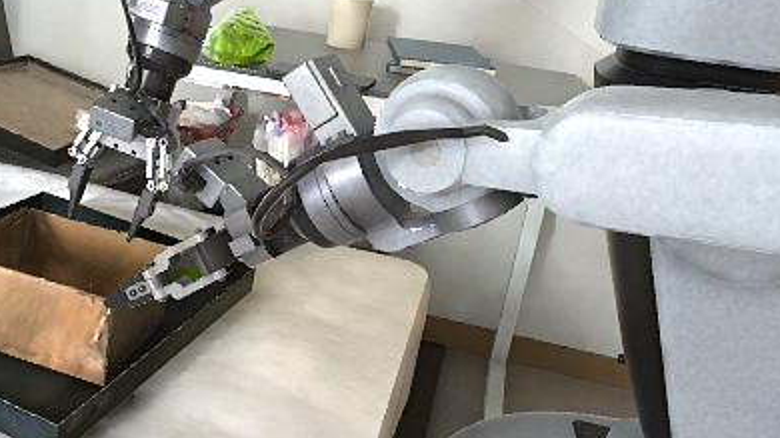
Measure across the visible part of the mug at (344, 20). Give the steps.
Actual size ≈ 7.5 cm
Endpoints: (328, 18), (369, 25)
Size in pixels = √((369 − 328)² + (25 − 18)²) = 42 px
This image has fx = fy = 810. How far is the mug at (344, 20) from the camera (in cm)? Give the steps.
Depth = focal length × actual size ÷ size in pixels = 810 × 7.5 ÷ 42 = 144.6 cm
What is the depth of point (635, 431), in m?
0.905
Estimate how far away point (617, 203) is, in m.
0.442
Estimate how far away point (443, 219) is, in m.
0.522
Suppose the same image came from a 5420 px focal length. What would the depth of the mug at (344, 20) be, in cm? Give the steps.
Depth = focal length × actual size ÷ size in pixels = 5420 × 7.5 ÷ 42 = 967.9 cm
